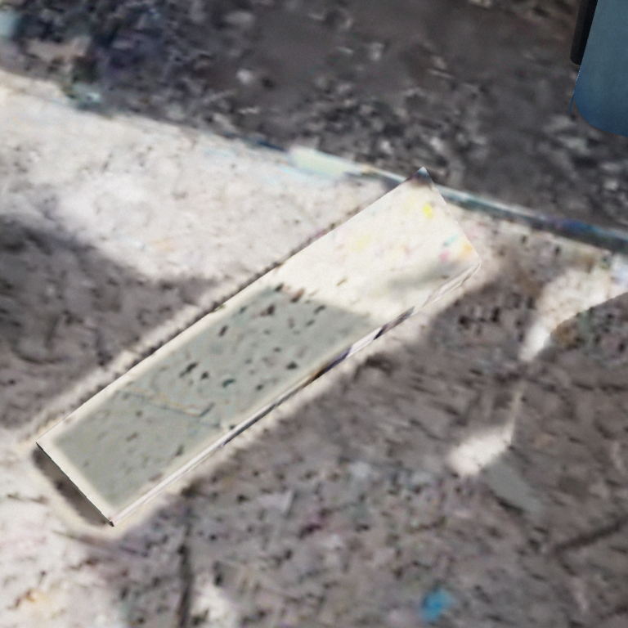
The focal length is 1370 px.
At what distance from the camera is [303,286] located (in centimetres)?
139.4

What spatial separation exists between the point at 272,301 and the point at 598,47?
1.375 feet

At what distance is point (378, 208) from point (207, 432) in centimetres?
30.1

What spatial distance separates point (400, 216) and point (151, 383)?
31.4cm

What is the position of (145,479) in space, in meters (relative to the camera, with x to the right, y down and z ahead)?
(-0.161, 0.159, 1.310)

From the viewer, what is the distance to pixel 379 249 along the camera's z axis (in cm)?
141.3

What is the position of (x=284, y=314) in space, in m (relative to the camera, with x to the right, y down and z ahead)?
(-0.029, 0.000, 1.381)

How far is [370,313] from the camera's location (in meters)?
1.383

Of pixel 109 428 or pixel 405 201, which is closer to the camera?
pixel 109 428

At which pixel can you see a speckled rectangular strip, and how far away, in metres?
(417, 253), 1.411 metres

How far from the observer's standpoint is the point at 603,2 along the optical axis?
1.333 metres

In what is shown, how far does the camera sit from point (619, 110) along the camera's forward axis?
4.789 feet

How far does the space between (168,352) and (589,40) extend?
53.9 cm

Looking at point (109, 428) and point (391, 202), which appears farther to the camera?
point (391, 202)

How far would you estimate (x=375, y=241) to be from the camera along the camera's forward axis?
1416 mm

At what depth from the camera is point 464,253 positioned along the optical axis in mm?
1413

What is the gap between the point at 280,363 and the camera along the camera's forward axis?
1.360 meters
